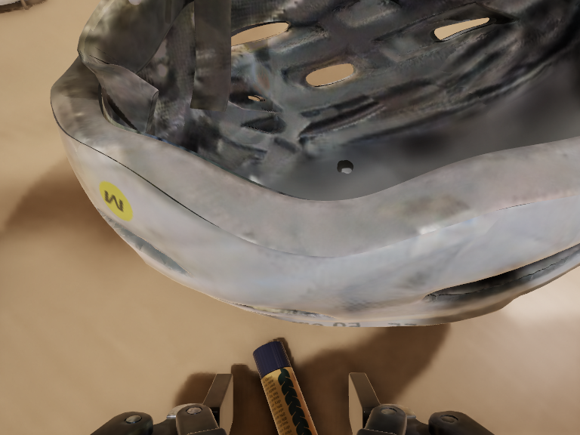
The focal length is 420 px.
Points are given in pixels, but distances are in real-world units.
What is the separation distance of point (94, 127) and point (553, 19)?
0.20 meters

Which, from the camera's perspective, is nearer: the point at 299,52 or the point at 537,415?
the point at 537,415

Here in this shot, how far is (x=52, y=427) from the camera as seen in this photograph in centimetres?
19.2

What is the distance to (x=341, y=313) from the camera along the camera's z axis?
0.464 feet

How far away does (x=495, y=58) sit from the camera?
22.9 cm

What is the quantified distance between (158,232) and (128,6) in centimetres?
8.6

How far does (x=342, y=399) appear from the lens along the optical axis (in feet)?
0.65

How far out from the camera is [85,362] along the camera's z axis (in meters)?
0.21

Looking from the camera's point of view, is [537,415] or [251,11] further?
[251,11]

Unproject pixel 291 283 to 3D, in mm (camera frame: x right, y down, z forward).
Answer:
(0, 20, 125)

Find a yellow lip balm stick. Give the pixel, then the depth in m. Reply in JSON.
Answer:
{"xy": [279, 394], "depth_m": 0.186}

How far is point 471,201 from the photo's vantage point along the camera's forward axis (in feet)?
0.34

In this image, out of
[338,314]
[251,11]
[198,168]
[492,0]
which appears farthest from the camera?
[251,11]

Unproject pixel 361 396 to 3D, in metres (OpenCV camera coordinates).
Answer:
(0.027, 0.068, 0.161)

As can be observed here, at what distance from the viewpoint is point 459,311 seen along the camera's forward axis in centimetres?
14.4

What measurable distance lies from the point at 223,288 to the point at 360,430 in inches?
2.35

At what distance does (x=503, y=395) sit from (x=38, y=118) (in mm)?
344

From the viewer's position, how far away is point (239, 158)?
24.2 cm
